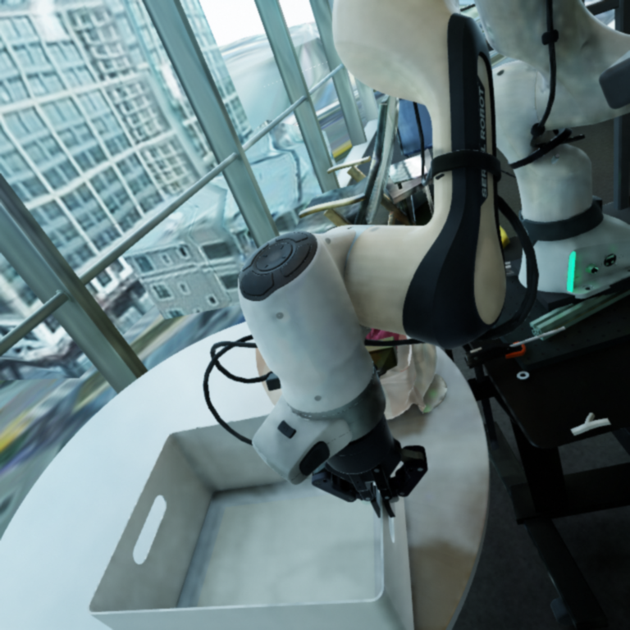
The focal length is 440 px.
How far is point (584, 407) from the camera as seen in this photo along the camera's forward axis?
65.5cm

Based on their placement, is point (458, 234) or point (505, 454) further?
point (505, 454)

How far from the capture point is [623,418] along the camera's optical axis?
2.031 ft

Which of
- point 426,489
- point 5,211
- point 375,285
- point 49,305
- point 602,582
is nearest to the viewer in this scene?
point 375,285

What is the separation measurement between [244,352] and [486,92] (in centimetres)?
93.3

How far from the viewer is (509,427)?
1.56 metres

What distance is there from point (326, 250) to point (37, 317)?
4.689 feet

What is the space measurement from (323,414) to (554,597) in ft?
3.80

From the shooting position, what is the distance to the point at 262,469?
2.511 ft

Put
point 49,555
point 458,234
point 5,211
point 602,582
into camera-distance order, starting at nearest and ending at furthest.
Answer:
point 458,234
point 49,555
point 602,582
point 5,211

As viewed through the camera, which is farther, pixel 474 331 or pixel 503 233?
pixel 503 233

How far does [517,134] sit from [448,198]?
46.3 cm

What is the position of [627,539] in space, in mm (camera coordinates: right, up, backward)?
(835, -599, -1168)

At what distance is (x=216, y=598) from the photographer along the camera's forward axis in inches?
25.09

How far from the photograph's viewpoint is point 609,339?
72.4 cm

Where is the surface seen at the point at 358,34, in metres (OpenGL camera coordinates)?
(0.036, 0.234, -0.365)

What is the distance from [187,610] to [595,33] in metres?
0.86

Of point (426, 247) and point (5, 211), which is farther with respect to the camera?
point (5, 211)

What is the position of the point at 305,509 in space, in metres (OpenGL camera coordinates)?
(-0.015, -0.313, -0.702)

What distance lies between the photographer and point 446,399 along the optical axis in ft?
2.65

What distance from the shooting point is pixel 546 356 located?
0.74 meters

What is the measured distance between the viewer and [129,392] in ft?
3.98

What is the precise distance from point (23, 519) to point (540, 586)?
126.9 cm
